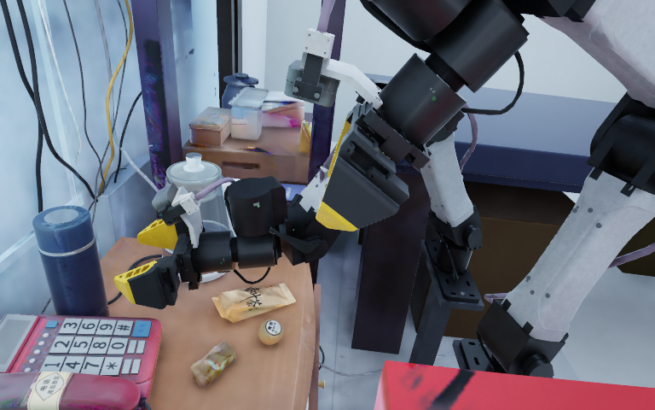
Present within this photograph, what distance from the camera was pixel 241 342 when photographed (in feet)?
2.009

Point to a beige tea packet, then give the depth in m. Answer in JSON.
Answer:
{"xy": [273, 296], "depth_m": 0.687}

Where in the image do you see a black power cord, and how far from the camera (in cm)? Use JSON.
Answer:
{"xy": [8, 23], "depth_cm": 47.2}

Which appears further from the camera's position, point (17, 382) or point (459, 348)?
point (459, 348)

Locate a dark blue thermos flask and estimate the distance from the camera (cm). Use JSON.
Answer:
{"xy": [87, 292], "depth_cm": 56.2}

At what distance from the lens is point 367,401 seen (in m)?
1.045

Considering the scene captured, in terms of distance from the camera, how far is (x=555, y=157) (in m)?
0.883

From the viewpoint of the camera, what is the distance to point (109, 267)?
73.0cm

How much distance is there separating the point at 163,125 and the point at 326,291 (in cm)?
86.0

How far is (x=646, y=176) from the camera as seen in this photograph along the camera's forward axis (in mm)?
387

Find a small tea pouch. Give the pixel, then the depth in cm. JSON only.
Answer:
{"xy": [212, 360], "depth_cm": 55.8}

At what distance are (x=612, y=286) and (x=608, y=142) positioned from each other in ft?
4.977

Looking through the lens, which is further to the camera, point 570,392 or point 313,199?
point 313,199

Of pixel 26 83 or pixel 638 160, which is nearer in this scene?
pixel 638 160

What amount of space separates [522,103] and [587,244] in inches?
40.47

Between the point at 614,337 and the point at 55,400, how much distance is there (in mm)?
1574

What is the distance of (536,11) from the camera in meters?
0.287

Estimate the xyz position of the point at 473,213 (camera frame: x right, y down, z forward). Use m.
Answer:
(0.263, 0.015, 0.731)

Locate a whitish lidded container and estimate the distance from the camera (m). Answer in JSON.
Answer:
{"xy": [251, 119], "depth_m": 0.854}

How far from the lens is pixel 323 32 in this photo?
0.298 meters

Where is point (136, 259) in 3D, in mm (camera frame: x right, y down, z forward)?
(-357, 101, 760)

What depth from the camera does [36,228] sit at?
0.504 m
